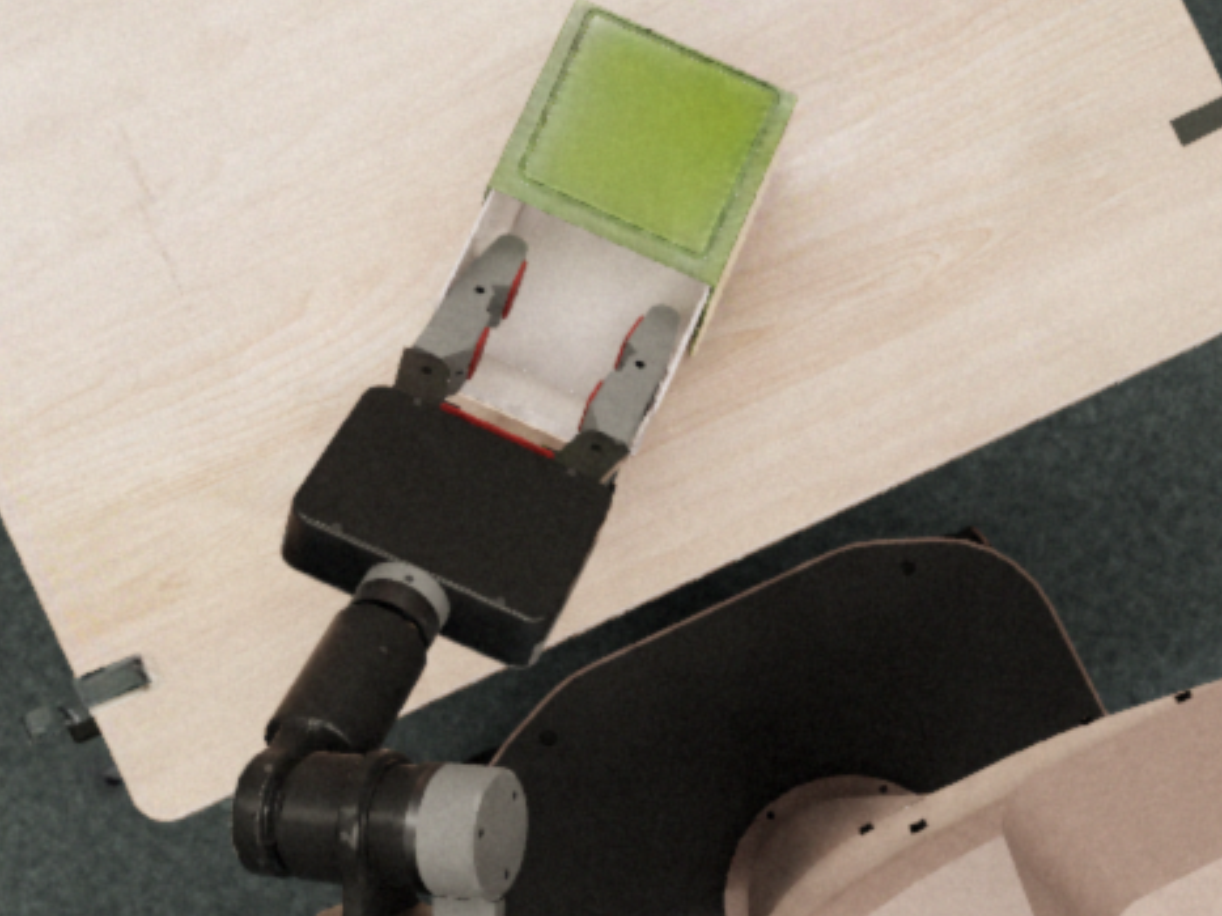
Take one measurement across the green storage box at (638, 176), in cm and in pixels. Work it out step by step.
Physical size ~ 14.2 cm
Edges: (518, 122), (748, 227)
Size in pixels = sqrt((748 - 518)**2 + (227 - 122)**2) = 253 px
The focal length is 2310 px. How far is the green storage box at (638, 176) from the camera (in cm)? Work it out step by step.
Depth = focal length * physical size / size in pixels = 2310 * 14.2 / 253 = 129.7 cm
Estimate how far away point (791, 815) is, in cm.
176.2
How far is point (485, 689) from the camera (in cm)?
201.3
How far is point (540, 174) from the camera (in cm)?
130.3
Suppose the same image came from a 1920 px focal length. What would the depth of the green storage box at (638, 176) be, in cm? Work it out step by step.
Depth = focal length * physical size / size in pixels = 1920 * 14.2 / 253 = 107.8 cm
